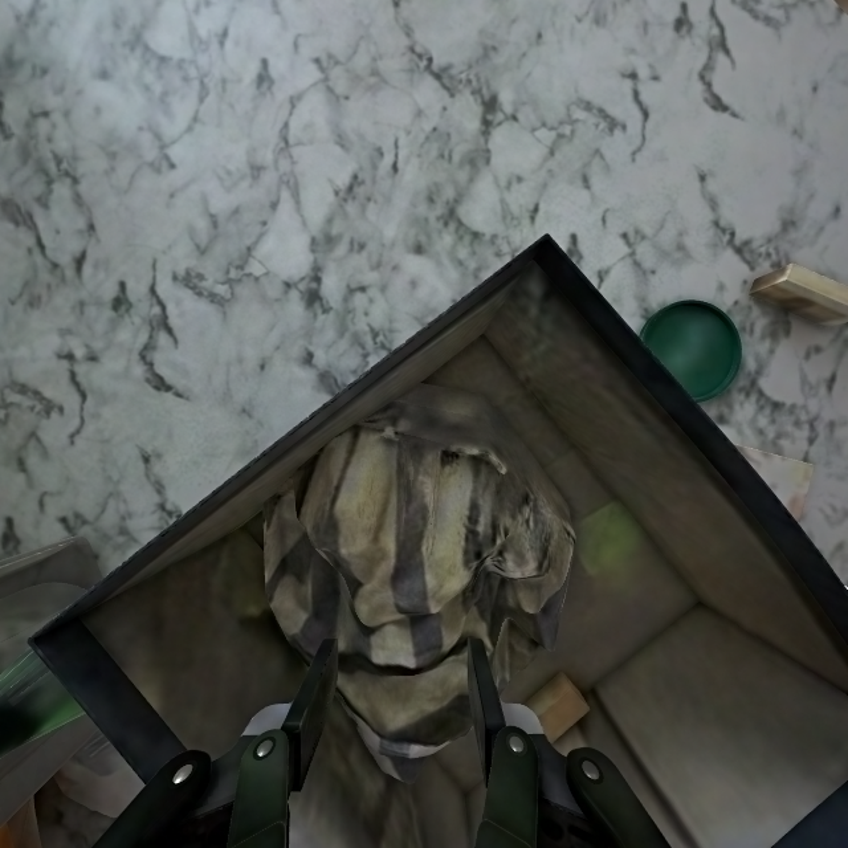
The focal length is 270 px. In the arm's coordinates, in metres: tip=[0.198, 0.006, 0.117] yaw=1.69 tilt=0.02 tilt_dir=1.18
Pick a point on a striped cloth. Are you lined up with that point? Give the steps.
Striped cloth: pixel (390, 545)
Spot straight below the gripper: (406, 611)
Error right in the picture ≈ -0.008 m
Error up in the picture ≈ 0.039 m
Picture right, in the arm's axes = (cos(yaw), sin(yaw)) = (cos(1.69), sin(1.69)) = (-0.119, 0.993)
Picture up, in the arm's axes = (-sin(yaw), cos(yaw)) = (-0.993, -0.119)
Move = error right × picture right + error up × picture up = -0.008 × (-0.119, 0.993) + 0.039 × (-0.993, -0.119) = (-0.038, -0.013) m
Target = tip + move = (0.198, 0.006) + (-0.038, -0.013) = (0.160, -0.007) m
Distance to move = √((-0.038)² + (-0.013)²) = 0.040 m
Lined up (within 0.02 m)? 0.040 ≥ 0.02, so no
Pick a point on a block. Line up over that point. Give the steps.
Block: pixel (804, 284)
Spot straight below the gripper: (406, 611)
Error right in the picture ≈ 0.310 m
Error up in the picture ≈ 0.215 m
Picture right, in the arm's axes = (cos(yaw), sin(yaw)) = (cos(1.69), sin(1.69)) = (-0.119, 0.993)
Picture up, in the arm's axes = (-sin(yaw), cos(yaw)) = (-0.993, -0.119)
Move = error right × picture right + error up × picture up = 0.310 × (-0.119, 0.993) + 0.215 × (-0.993, -0.119) = (-0.250, 0.282) m
Target = tip + move = (0.198, 0.006) + (-0.250, 0.282) = (-0.052, 0.288) m
Distance to move = √((-0.250)² + 0.282²) = 0.377 m
Lined up before the move (within 0.02 m)? 0.377 ≥ 0.02, so no
